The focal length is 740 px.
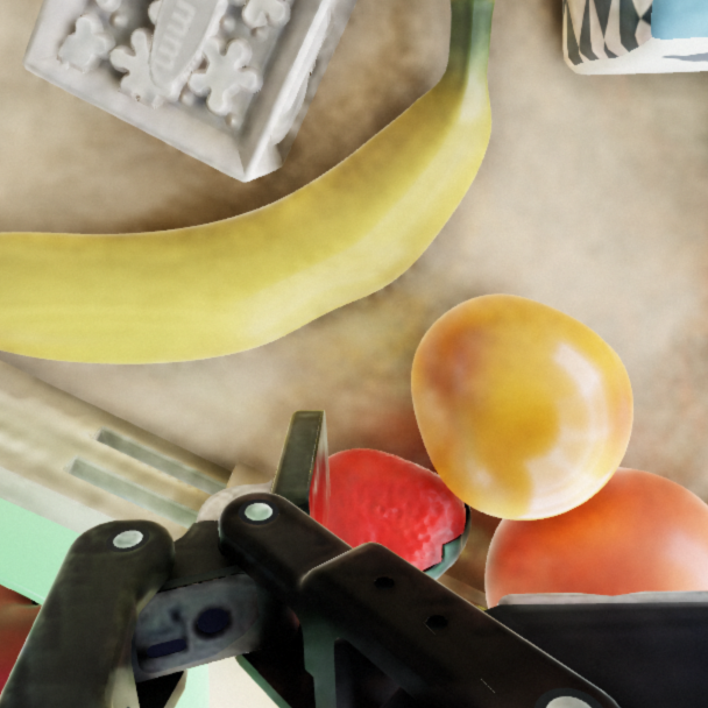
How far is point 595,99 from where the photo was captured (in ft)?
0.678

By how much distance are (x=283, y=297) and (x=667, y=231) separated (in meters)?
0.116

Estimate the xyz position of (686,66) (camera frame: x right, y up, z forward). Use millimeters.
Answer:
(73, 63, 159)

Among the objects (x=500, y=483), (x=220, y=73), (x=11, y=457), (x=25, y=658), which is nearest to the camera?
(x=25, y=658)

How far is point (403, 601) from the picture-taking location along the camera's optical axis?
8.7 centimetres

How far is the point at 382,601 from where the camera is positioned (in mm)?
87

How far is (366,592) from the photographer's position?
0.089 m

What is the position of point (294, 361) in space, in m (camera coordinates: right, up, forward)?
(-0.019, -0.002, 0.236)

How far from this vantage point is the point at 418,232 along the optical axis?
0.194 meters

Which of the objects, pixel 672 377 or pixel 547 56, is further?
pixel 672 377

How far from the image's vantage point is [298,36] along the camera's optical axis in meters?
0.157

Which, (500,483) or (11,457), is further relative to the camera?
(11,457)

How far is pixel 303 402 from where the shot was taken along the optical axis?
0.788 feet

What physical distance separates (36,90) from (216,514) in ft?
0.493

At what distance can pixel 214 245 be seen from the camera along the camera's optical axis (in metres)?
0.194

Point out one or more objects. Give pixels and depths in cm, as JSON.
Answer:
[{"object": "yellow banana", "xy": [348, 245], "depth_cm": 18.9}, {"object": "toy peach", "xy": [560, 419], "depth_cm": 17.4}, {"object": "gray cube", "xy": [141, 40], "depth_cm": 15.9}]

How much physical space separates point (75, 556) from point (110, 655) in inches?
0.85

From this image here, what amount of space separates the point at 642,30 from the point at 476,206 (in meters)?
0.086
